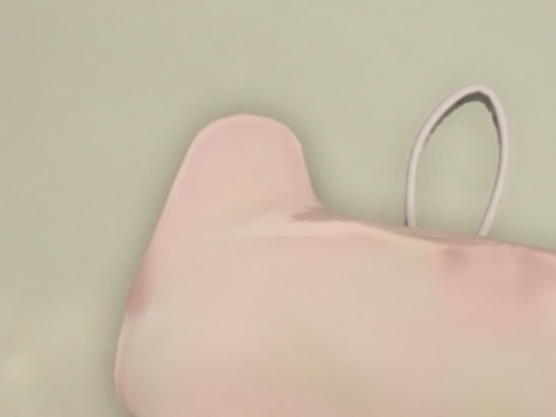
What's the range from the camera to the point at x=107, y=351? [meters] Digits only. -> 0.137
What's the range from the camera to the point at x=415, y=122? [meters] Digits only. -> 0.138
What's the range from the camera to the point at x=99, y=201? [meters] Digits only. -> 0.140
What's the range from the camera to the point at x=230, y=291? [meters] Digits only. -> 0.108
